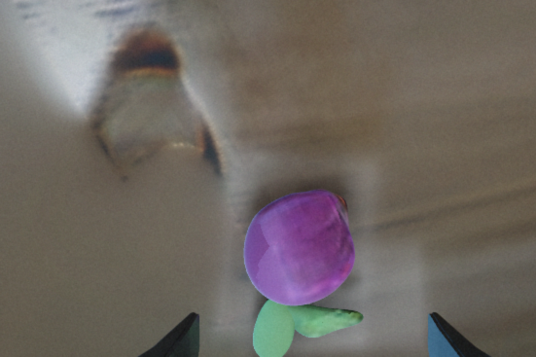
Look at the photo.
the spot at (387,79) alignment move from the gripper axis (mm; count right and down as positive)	(32, -86)
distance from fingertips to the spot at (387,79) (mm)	113
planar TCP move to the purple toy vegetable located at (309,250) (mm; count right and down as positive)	(-1, -16)
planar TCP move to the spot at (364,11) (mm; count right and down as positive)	(21, -113)
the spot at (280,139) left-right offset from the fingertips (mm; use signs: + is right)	-15
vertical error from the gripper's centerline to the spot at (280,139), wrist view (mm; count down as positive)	-60
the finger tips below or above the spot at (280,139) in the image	below
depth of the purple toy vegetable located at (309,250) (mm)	214
